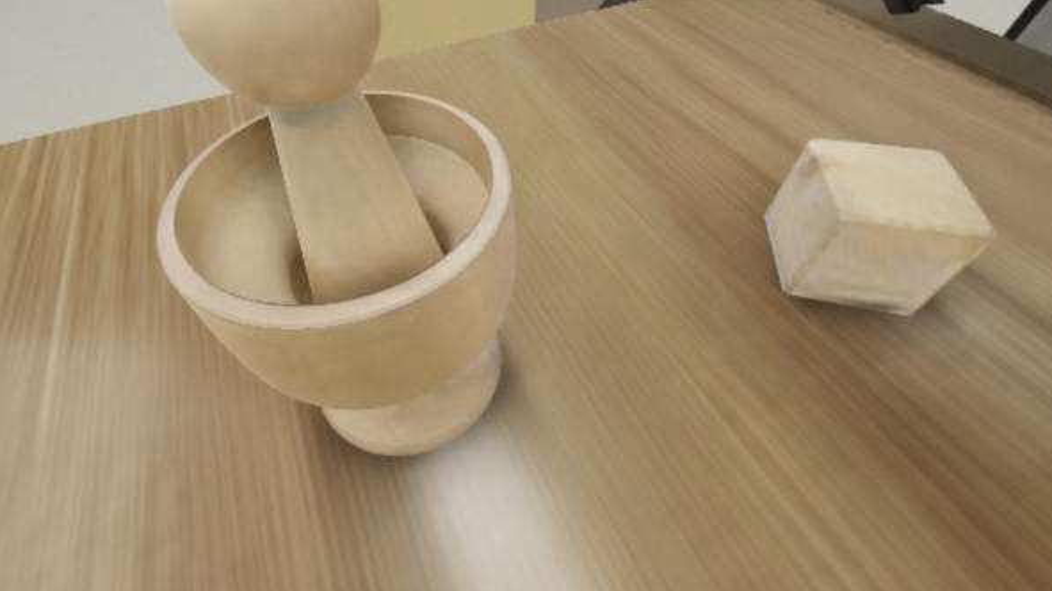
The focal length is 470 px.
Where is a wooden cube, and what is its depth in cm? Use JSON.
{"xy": [910, 232], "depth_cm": 9.8}
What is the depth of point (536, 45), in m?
0.207
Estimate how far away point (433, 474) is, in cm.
9.3
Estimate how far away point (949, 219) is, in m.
0.098
